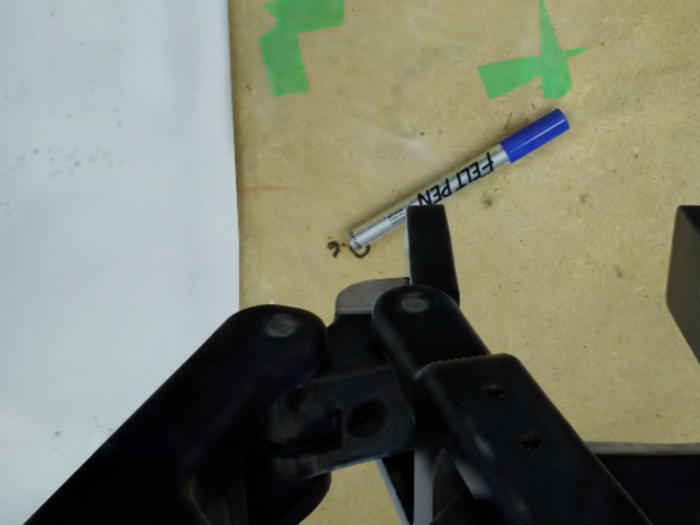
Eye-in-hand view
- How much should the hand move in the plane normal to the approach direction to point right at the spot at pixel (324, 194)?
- left: 8.0cm / down: 13.8cm
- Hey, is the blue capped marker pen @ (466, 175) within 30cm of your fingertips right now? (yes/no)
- no
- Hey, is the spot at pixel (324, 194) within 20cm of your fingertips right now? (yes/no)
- no
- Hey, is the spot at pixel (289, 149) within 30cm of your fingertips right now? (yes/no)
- no
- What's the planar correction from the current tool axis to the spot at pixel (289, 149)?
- left: 10.0cm / down: 10.5cm
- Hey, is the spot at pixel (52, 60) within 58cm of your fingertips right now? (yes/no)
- yes
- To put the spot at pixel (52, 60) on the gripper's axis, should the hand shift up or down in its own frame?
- down
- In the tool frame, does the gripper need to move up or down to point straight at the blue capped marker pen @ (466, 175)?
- down
